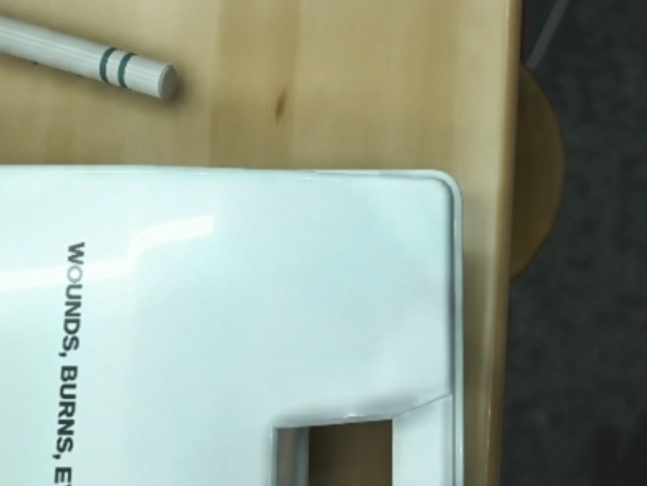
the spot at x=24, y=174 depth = 5.9 inches
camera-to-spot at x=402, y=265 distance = 5.8 inches
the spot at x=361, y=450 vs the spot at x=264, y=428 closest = the spot at x=264, y=428
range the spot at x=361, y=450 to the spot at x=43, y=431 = 3.5 inches
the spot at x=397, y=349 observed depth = 5.8 inches
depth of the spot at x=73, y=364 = 5.7 inches
